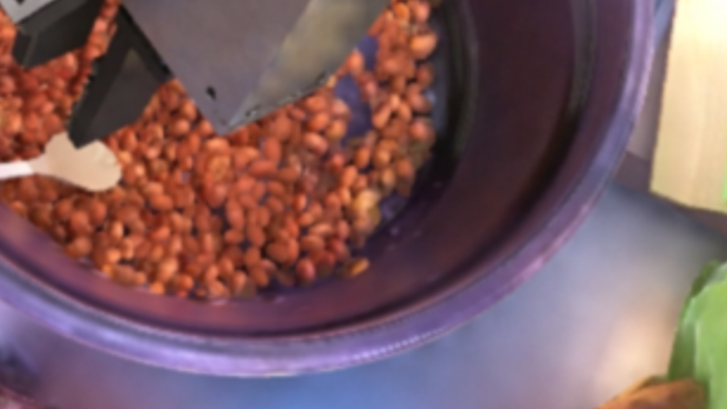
(1) Is the purple plastic bowl near (503,216) nearer to the point the photo was taken from than the peanuts near (399,48)?
A: No
B: Yes
Solution: B
(2) If you measured straight from the purple plastic bowl near (503,216) to the peanuts near (399,48) with a ruler, what would you get?
A: 58.0cm
B: 12.1cm
C: 26.5cm
Solution: B
(3) Estimate the distance that separates the white plastic spoon near (84,173) and point (564,173).
A: 20.8cm
B: 38.3cm
Solution: A
(4) the white plastic spoon near (84,173) further than 30cm from cam
A: Yes
B: No
Solution: A
